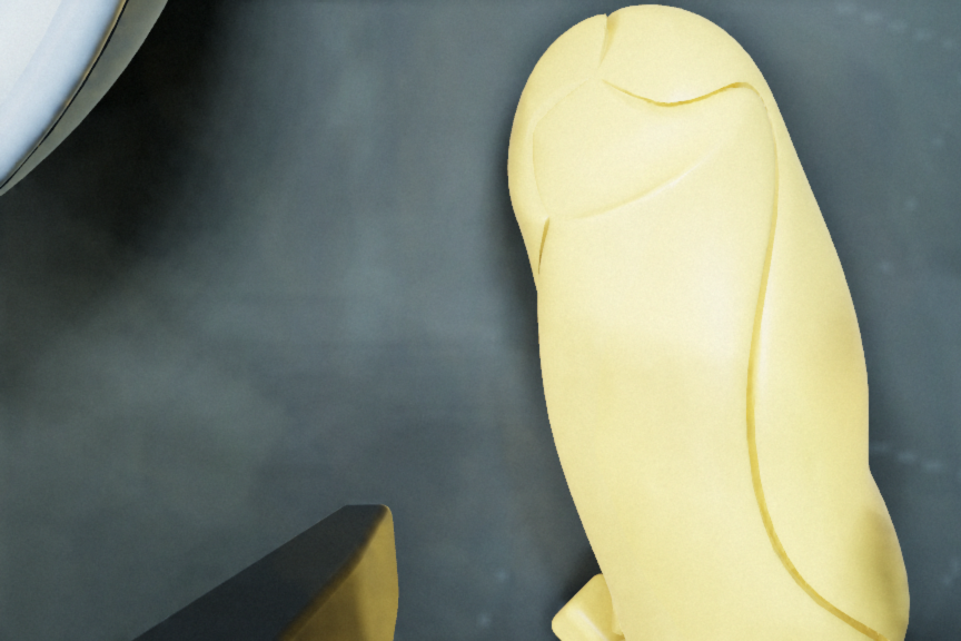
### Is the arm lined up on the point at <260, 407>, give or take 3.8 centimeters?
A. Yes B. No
B

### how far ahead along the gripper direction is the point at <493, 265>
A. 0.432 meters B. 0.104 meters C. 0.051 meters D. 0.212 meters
C

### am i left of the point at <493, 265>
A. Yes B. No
B

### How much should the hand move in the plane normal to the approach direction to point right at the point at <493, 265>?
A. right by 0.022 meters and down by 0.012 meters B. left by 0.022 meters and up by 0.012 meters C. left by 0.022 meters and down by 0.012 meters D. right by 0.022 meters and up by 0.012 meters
B

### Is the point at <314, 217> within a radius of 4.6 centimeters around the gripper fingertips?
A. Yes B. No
B

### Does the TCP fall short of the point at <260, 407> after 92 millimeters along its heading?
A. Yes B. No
B

